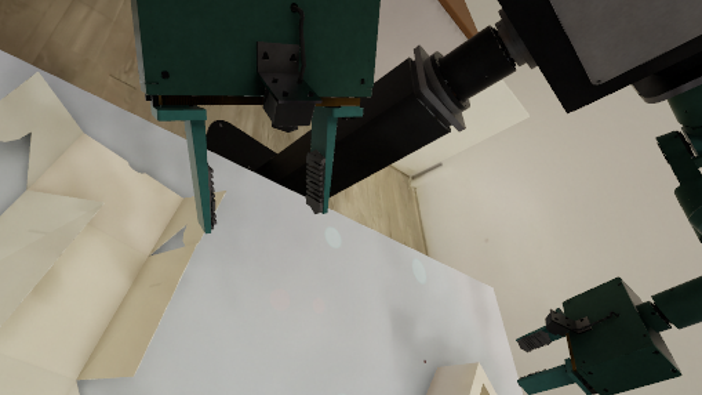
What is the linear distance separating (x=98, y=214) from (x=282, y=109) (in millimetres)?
262

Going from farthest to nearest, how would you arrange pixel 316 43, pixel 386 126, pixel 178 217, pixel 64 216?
pixel 386 126
pixel 178 217
pixel 64 216
pixel 316 43

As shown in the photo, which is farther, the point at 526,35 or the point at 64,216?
the point at 526,35

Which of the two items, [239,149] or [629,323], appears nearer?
[629,323]

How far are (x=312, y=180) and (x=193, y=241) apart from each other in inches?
5.82

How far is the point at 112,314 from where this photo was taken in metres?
0.311

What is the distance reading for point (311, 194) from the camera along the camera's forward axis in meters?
0.287

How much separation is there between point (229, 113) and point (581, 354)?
161.6cm

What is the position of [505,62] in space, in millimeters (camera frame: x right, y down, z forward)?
(271, -243, 675)

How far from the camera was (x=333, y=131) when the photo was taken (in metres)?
0.263

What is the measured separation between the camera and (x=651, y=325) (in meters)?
0.486

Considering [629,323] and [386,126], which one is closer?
[629,323]

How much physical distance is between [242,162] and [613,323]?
954 millimetres

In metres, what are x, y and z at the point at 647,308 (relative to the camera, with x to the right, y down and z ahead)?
(0.366, 0.138, 0.492)

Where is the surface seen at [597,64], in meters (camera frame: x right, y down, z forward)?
(0.407, -0.224, 0.645)

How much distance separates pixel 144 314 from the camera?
289 mm

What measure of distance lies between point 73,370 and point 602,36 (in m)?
0.803

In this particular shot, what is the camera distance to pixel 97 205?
0.292m

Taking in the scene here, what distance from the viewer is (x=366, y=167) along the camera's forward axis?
0.876m

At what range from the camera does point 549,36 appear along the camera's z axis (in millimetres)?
605

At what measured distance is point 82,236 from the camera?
0.315 meters

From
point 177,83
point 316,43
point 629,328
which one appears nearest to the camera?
point 177,83

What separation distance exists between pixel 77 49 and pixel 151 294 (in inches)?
54.87
